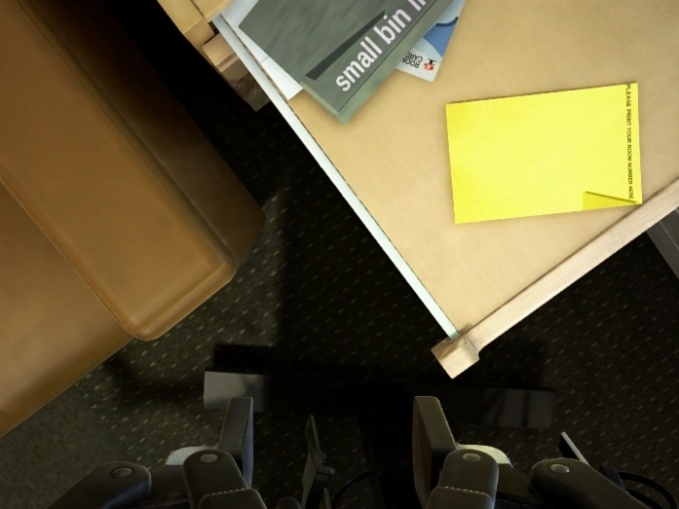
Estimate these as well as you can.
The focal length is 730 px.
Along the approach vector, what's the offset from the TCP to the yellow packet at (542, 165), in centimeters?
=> Around 37.4 centimeters to go.
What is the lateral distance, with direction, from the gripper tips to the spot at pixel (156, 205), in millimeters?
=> 124 millimeters left, more or less.
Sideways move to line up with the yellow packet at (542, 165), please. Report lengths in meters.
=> About 0.177 meters right.
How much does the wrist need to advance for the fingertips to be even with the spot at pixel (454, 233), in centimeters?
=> 37.2 centimeters along the approach axis.
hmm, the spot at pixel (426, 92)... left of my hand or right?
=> Right.
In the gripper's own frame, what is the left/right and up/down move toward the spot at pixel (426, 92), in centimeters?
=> Move the gripper 8.6 centimeters right and 10.3 centimeters up.
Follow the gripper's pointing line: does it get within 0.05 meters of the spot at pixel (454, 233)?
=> Nope
